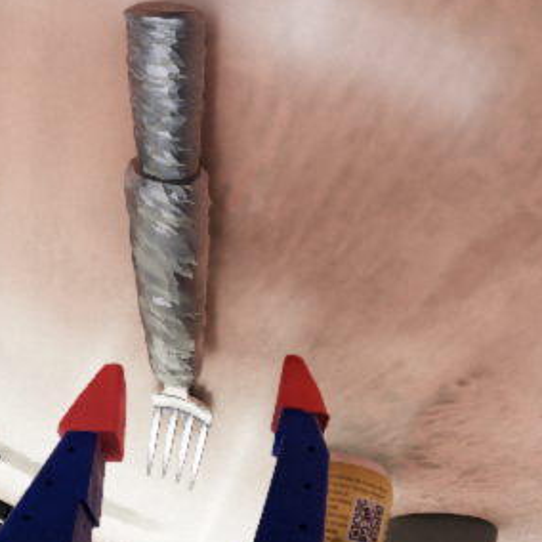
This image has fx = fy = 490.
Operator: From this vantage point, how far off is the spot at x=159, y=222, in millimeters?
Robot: roughly 100 mm
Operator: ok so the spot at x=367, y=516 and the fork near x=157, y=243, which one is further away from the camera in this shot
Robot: the spot at x=367, y=516
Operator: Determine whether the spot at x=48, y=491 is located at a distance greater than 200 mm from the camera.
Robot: nope
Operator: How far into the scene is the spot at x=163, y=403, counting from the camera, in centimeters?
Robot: roughly 19.9 cm
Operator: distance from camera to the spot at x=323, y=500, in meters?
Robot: roughly 0.098 m
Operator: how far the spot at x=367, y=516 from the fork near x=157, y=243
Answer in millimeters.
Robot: roughly 146 mm
